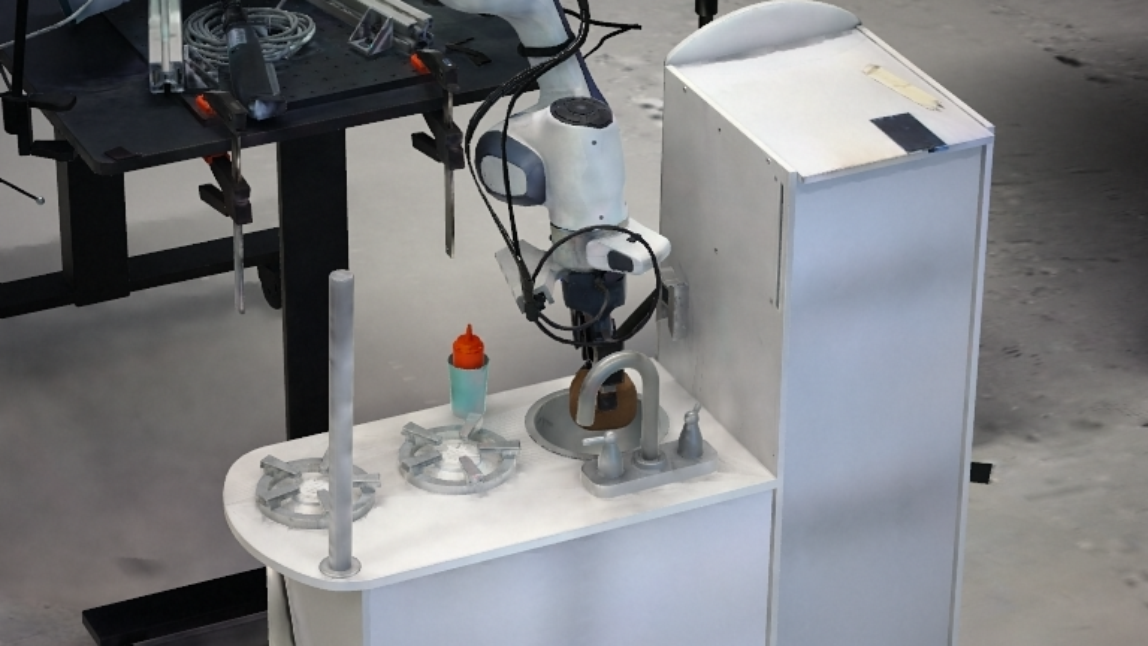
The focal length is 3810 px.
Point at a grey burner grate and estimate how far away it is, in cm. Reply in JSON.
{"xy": [461, 468], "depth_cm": 421.1}
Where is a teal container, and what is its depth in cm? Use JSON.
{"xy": [473, 395], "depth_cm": 432.2}
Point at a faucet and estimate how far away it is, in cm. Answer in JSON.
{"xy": [650, 377], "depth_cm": 417.0}
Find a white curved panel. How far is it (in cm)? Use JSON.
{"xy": [773, 15], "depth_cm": 431.2}
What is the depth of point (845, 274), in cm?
416.3
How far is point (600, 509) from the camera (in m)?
4.175
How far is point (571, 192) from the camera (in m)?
4.154
